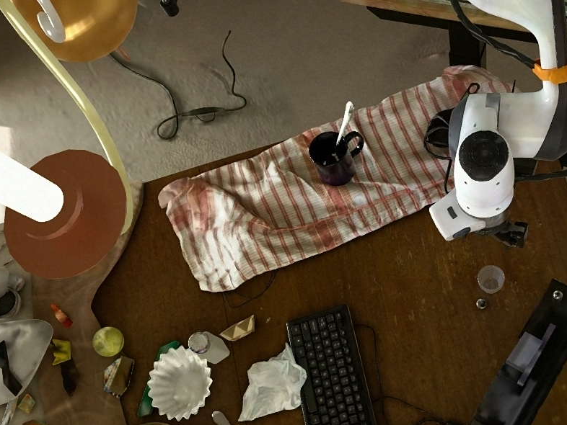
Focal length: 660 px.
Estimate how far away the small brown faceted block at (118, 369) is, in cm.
140.2
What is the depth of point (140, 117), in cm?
259.2
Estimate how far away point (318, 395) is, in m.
1.324
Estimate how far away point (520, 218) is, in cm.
135.5
